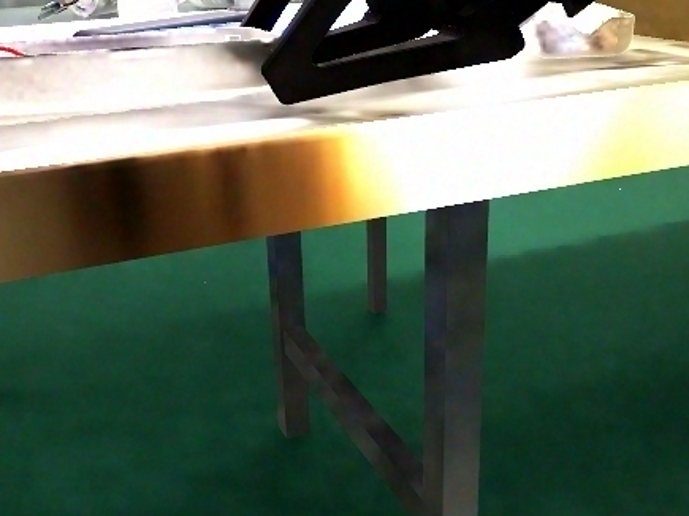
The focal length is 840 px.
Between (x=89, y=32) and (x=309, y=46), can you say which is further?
(x=89, y=32)

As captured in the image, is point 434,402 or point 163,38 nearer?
point 163,38

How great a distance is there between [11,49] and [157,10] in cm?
50.4

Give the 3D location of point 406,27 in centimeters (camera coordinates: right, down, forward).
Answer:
(2.4, -8.9, 32.4)

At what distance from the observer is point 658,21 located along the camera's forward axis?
0.387 meters

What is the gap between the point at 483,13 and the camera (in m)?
0.260

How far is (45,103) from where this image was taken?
9.44 inches

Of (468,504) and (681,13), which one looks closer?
(681,13)

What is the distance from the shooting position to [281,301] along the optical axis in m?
1.213

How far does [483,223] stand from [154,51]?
505mm

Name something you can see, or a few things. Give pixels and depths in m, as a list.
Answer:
- white shell (198, 72): 0.253 m

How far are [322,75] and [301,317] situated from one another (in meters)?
0.985

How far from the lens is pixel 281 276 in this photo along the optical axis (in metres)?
1.199

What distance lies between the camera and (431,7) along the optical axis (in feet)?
1.033

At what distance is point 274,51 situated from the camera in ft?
0.844

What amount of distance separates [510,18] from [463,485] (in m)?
0.627

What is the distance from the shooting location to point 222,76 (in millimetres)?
257

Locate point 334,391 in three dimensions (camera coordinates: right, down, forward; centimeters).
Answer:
(-1.3, 16.9, 106.5)
